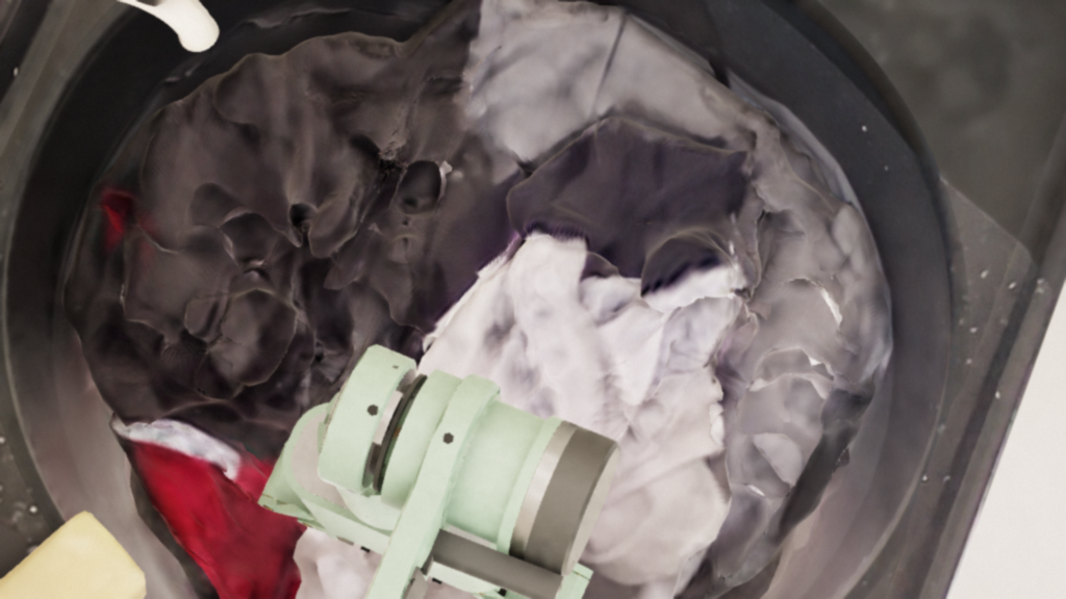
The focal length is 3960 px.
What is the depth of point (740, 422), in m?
1.994
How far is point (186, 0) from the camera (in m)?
1.718
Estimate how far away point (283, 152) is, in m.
2.000
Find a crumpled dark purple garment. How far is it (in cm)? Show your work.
Pixel: (681, 230)
Endpoints: (520, 182), (757, 246)
Span in pixels = √((757 - 520)² + (246 - 182)²) = 245 px
Real span ≈ 12.5 cm
Distance = focal length × real span / span in pixels = 3960 × 12.5 / 245 = 202.0 cm
